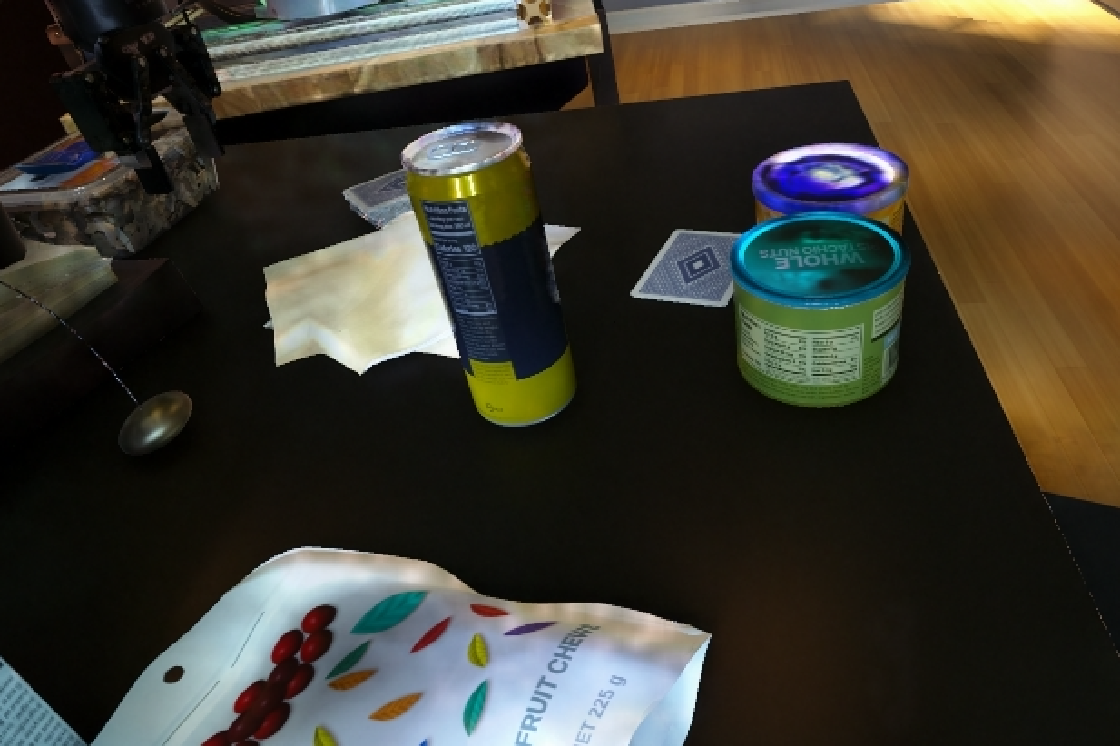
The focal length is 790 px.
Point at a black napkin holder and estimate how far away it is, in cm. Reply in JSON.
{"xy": [127, 325], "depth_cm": 51.3}
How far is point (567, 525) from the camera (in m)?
0.352
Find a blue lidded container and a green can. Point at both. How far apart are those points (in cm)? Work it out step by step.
Blue lidded container: at (855, 171), depth ~ 45.1 cm
Green can: at (805, 360), depth ~ 37.5 cm
Offset across the image ~ 11.7 cm
Depth offset = 45.1 - 37.5 = 7.6 cm
Distance = sqrt(offset across the image**2 + depth offset**2) = sqrt(11.7**2 + 7.6**2) = 14.0 cm
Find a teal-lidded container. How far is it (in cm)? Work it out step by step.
Position in the image: (794, 245)
Edges: (730, 259), (911, 259)
Span in pixels = 911 - 730 = 181 px
Real span ~ 8.4 cm
Distance = focal length * real span / span in pixels = 790 * 8.4 / 181 = 36.7 cm
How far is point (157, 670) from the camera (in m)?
0.308
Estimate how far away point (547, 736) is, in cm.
23.2
